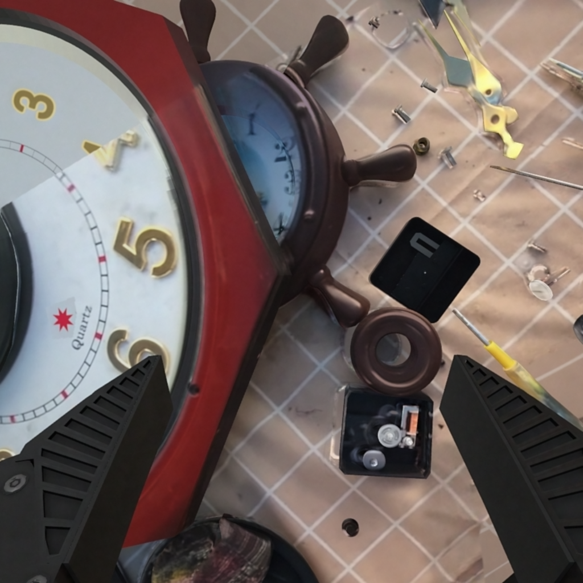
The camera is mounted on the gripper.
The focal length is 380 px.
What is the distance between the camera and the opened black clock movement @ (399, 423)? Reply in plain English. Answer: Close to 0.274m.
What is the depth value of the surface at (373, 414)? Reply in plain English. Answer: That's 0.276m.
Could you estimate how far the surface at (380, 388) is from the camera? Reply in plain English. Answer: 0.242m or so.
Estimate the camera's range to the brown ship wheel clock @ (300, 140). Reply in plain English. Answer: I'd say 0.256m.
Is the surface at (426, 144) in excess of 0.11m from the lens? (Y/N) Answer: Y
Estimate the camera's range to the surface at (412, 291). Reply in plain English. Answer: 0.266m.
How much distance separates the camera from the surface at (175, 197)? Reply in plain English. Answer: The depth is 0.232m.
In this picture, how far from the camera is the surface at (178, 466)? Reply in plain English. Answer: Close to 0.228m.
